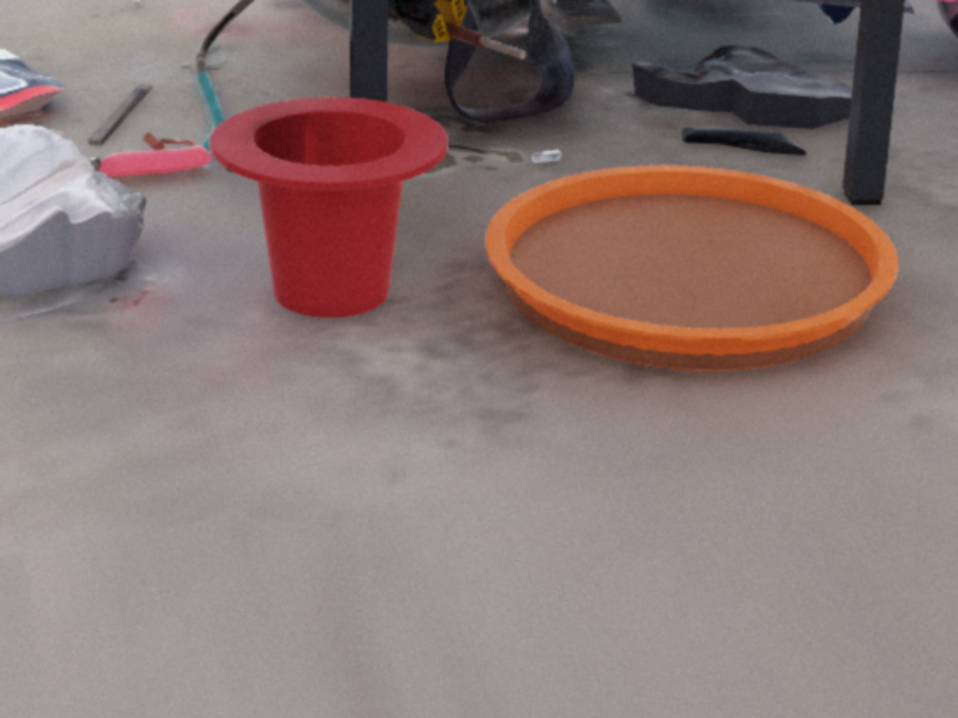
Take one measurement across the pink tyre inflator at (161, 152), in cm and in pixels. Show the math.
Actual size ≈ 14.1 cm
Opposite edges: (89, 158), (206, 149)
Apparent size = √((206 - 89)² + (158 - 149)²) = 117 px
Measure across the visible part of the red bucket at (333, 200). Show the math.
Actual size ≈ 22.9 cm
Opposite edges: (308, 98), (390, 283)
Apparent size = √((390 - 308)² + (283 - 98)²) = 202 px
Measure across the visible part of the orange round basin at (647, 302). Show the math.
Actual size ≈ 44.8 cm
Opposite edges: (488, 259), (896, 277)
Apparent size = √((896 - 488)² + (277 - 259)²) = 408 px
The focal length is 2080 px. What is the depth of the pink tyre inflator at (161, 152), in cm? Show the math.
Depth = focal length × actual size / apparent size = 2080 × 14.1 / 117 = 250.7 cm
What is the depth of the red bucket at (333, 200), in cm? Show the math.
Depth = focal length × actual size / apparent size = 2080 × 22.9 / 202 = 235.8 cm
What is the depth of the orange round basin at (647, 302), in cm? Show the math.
Depth = focal length × actual size / apparent size = 2080 × 44.8 / 408 = 228.4 cm
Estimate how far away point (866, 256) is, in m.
2.39
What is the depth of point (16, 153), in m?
2.29
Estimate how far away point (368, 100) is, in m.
2.33
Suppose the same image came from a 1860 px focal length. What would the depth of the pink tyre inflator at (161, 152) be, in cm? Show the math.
Depth = focal length × actual size / apparent size = 1860 × 14.1 / 117 = 224.2 cm
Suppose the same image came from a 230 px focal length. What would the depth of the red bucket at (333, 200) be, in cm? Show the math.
Depth = focal length × actual size / apparent size = 230 × 22.9 / 202 = 26.1 cm
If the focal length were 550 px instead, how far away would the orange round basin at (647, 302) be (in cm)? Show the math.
Depth = focal length × actual size / apparent size = 550 × 44.8 / 408 = 60.4 cm
